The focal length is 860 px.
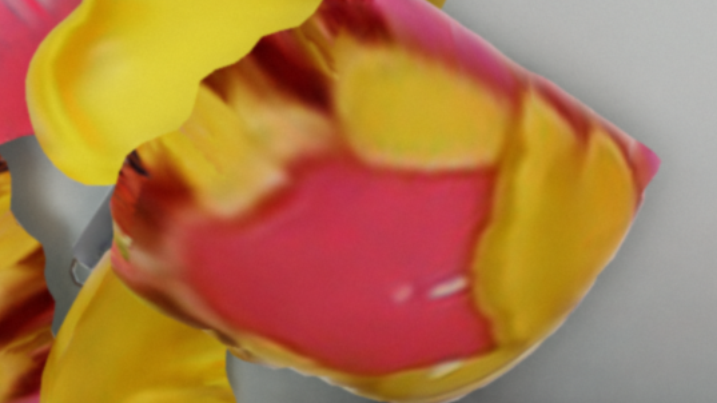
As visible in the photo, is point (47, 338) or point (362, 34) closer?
point (362, 34)

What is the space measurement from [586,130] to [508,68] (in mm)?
16

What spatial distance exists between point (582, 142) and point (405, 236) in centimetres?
3.0

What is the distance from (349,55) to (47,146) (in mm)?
42

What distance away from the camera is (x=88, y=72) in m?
0.118

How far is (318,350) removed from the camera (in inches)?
4.80

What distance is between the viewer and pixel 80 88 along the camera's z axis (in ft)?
0.383

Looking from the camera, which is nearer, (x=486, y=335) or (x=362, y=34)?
(x=362, y=34)

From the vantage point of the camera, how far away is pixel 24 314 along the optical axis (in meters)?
0.128

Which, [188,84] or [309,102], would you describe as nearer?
[309,102]

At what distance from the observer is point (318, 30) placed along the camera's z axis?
10.8cm

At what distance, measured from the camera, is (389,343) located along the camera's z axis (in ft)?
0.404

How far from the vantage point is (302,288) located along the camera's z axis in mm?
115

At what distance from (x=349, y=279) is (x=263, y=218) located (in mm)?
15

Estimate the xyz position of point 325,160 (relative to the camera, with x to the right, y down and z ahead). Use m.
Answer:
(-0.004, -0.005, 0.108)

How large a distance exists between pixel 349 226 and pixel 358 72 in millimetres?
20

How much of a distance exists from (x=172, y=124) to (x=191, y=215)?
2.1cm

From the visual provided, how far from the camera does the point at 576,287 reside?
0.133m

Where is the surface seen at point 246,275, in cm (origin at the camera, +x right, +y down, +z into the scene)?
(-1.5, 1.0, 11.2)

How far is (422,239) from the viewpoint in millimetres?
115

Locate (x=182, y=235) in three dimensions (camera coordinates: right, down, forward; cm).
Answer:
(-2.3, 0.4, 11.0)
